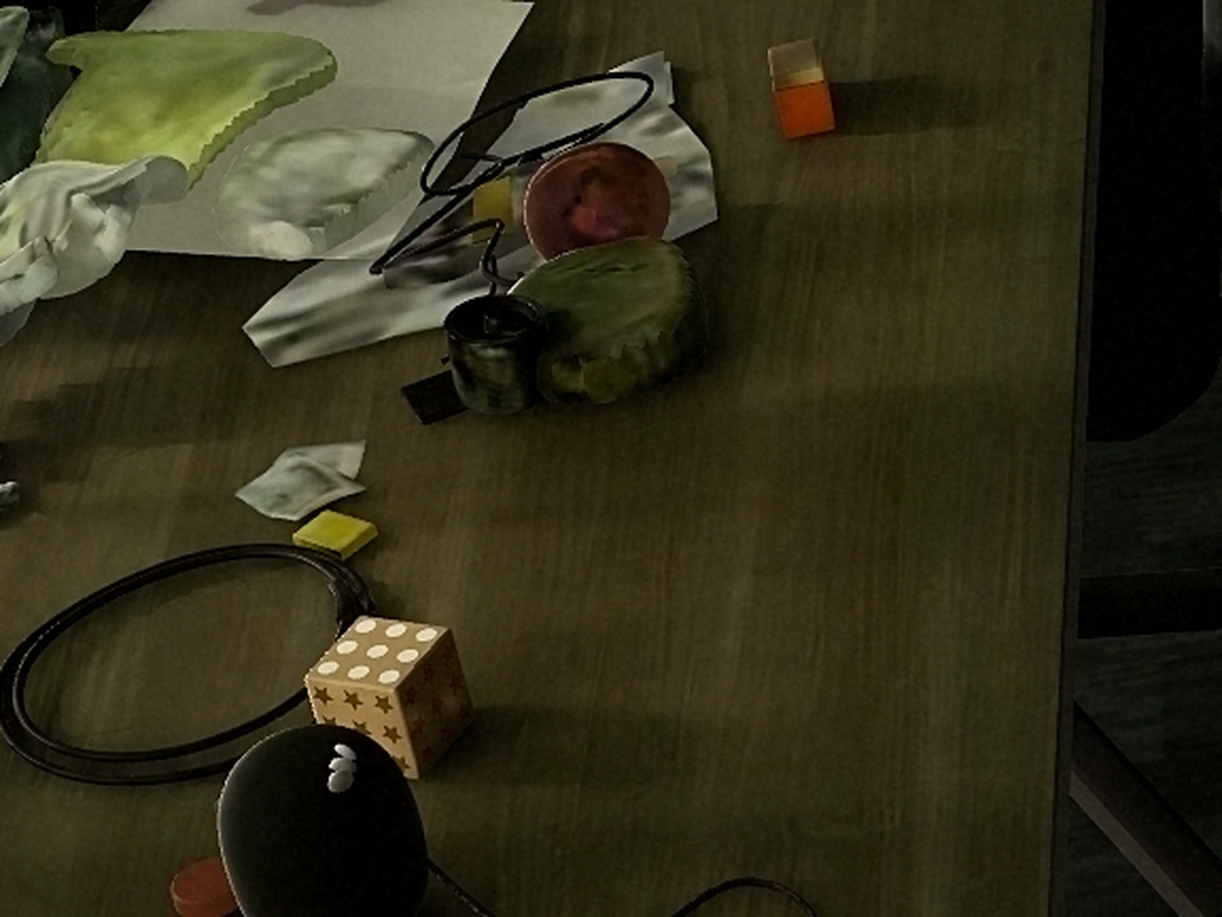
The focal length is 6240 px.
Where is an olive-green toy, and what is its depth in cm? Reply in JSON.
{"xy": [605, 323], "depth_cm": 341.0}
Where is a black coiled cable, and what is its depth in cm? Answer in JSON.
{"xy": [351, 616], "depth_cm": 326.3}
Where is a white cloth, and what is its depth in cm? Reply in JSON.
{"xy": [77, 215], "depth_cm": 353.5}
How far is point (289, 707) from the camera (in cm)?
320.9
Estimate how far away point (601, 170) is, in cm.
349.6
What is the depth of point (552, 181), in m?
3.504
